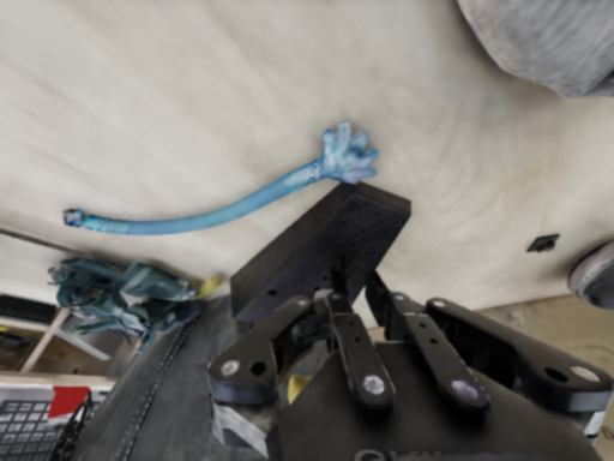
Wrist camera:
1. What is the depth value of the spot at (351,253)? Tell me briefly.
Somewhere near 183 mm.
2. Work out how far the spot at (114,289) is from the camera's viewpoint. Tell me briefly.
Estimated at 221 mm.
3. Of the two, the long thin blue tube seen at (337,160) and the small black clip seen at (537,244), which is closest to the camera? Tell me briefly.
The long thin blue tube, I think.
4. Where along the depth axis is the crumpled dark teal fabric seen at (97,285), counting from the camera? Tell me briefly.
Estimated at 209 mm.
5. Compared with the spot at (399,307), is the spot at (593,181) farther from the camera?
yep
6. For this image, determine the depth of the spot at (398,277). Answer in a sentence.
I'd estimate 270 mm.
